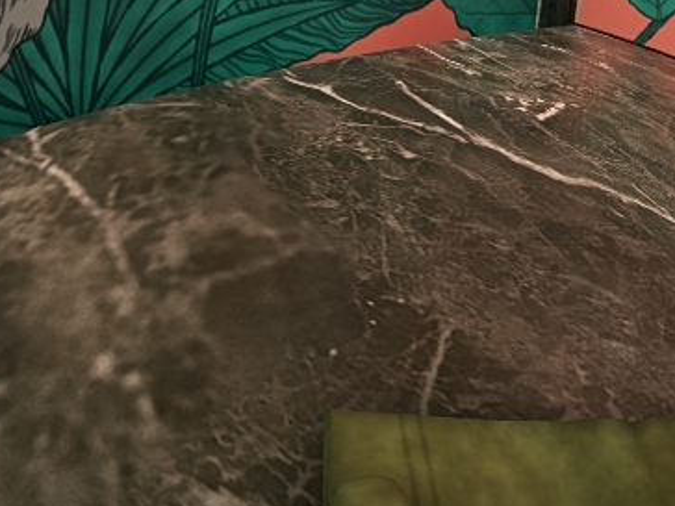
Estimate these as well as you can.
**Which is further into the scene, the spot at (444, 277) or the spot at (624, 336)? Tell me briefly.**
The spot at (444, 277) is farther.

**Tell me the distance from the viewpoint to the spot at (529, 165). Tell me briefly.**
22 centimeters from the camera.

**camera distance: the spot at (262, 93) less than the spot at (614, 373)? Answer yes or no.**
No

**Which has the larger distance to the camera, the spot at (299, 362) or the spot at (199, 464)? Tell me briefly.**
It's the spot at (299, 362).

